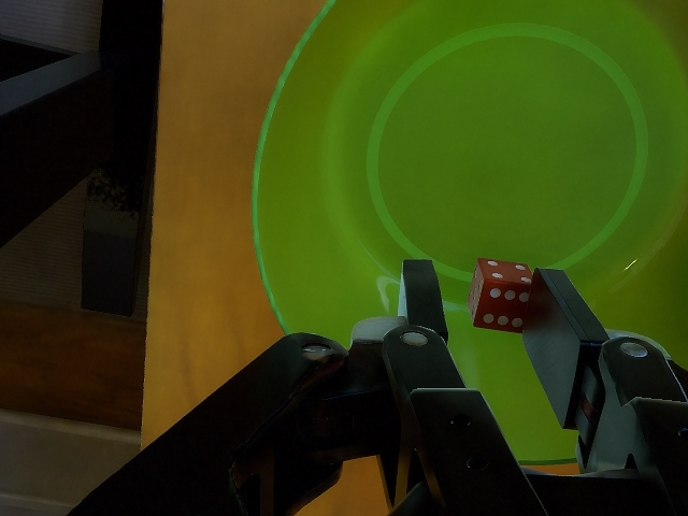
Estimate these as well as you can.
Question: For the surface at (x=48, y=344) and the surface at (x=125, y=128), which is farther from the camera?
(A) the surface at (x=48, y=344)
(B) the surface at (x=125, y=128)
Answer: (A)

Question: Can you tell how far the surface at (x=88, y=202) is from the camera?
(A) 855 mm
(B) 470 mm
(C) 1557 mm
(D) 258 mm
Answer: (A)

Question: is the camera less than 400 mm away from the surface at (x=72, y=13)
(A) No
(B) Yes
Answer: (A)

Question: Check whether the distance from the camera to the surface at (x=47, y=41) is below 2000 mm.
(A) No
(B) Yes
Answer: (B)

